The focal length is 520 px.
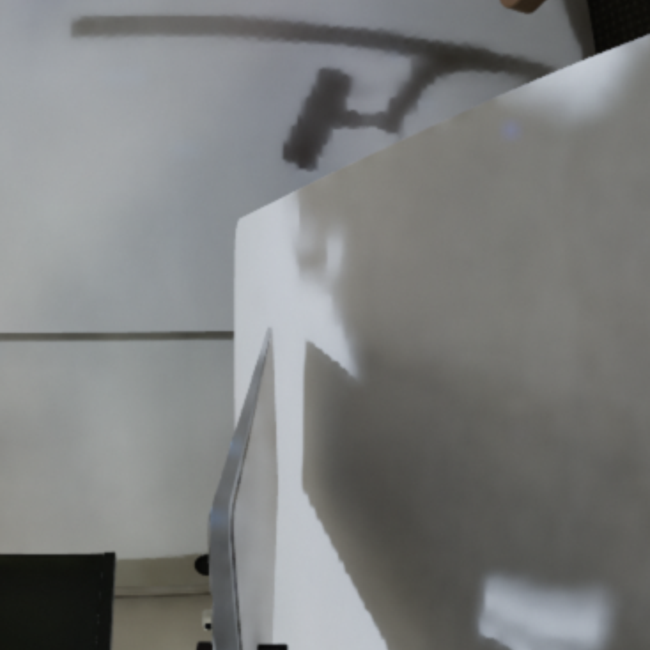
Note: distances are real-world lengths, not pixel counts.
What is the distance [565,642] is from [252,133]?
90.1 centimetres

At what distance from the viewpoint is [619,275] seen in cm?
10.9

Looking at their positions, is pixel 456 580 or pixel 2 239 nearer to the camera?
pixel 456 580

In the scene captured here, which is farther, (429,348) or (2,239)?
(2,239)

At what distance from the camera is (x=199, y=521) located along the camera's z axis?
39.34 inches

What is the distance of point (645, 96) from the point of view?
0.309 ft

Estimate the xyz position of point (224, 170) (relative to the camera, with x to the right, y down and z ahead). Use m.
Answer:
(-0.174, -0.270, 0.879)

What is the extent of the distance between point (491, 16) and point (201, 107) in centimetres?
69.1

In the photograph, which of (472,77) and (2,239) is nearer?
(2,239)

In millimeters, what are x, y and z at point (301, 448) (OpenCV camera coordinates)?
(-17, 94, 391)

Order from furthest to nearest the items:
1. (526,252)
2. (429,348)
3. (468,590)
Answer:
1. (429,348)
2. (468,590)
3. (526,252)

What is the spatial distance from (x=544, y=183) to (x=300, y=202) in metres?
0.269

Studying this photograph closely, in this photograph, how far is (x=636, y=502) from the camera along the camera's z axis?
10.1cm

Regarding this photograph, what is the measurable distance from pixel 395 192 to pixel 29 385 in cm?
88.5

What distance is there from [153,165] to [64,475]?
2.022ft

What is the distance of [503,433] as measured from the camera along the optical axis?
15.4 cm

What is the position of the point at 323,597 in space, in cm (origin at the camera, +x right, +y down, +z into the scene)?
(0.2, 19.2, 33.6)

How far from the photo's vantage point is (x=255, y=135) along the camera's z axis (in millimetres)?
887

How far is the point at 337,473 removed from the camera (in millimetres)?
310

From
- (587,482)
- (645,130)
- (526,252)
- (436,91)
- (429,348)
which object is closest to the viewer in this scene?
(645,130)

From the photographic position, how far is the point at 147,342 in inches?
36.48

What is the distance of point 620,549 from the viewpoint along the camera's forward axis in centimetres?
10.4

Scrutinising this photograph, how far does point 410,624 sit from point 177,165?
820mm
